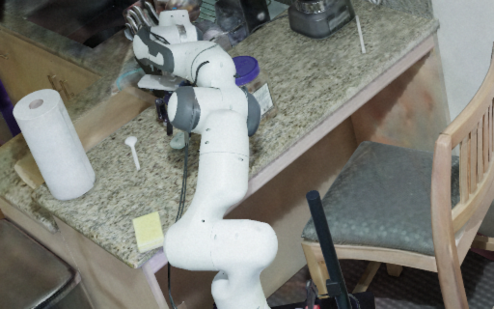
Ignore everything else; how wide is the yellow sponge at 148,228 in cm?
=> about 7 centimeters
Let's figure out how wide the white paper towel roll at 66,178 is. Use cm.
=> about 13 centimeters
How far away from the viewer does the white plastic spoon at 131,144 sit in cm?
=> about 287 centimeters
What is the longest dimension of the white paper towel roll at 66,178 in cm?
=> about 31 centimeters
